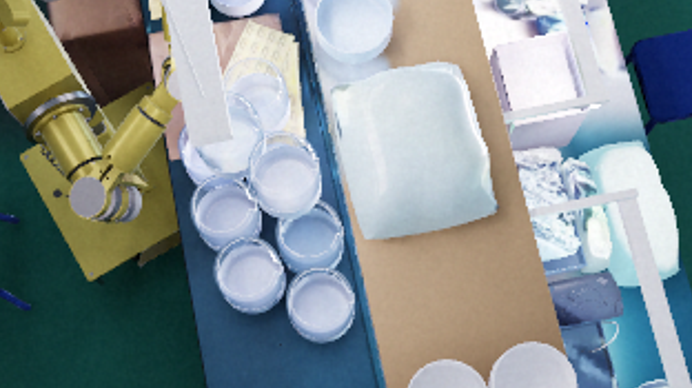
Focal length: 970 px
<question>How far off is the spot at (x=262, y=176) from whoever took this picture?</question>
<answer>approx. 2.49 meters</answer>
<question>How far are the spot at (x=149, y=295) and the spot at (x=105, y=100) from each other?</question>
<answer>approx. 0.70 meters</answer>
<question>How do the spot at (x=329, y=220) and the spot at (x=34, y=207) compare, which is closer to the camera?</question>
<answer>the spot at (x=329, y=220)</answer>
<question>If I'm looking through this camera, how far away is the white cup at (x=355, y=34)?</question>
<answer>approx. 2.32 meters</answer>
<question>How far away from the viewer does the spot at (x=169, y=242) sit?</question>
<answer>approx. 3.25 meters</answer>
